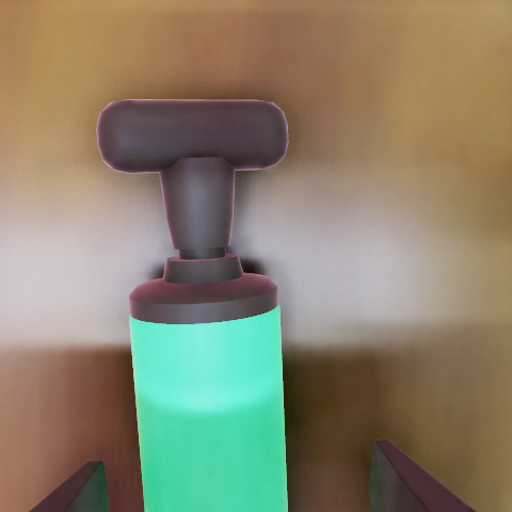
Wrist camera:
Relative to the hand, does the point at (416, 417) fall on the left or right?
Right.
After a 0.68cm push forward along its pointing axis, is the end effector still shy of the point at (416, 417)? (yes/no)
Yes.
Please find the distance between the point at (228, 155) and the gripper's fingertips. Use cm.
6cm.
